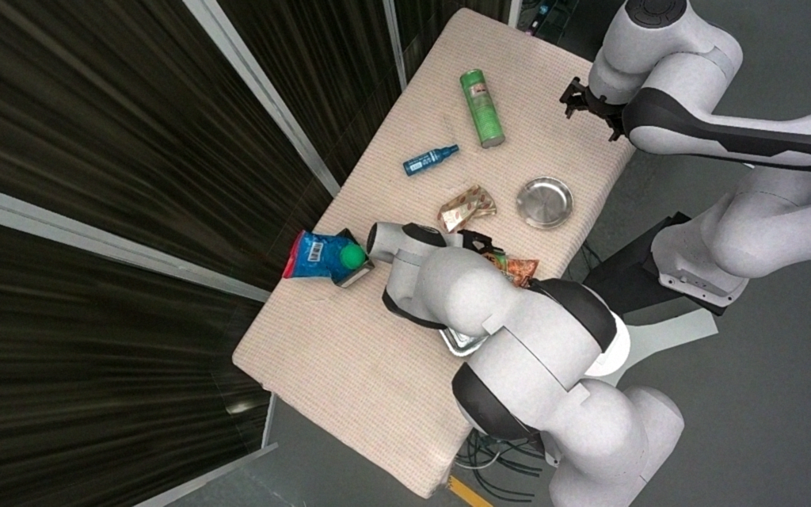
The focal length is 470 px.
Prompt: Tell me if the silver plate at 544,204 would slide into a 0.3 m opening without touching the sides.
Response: Yes

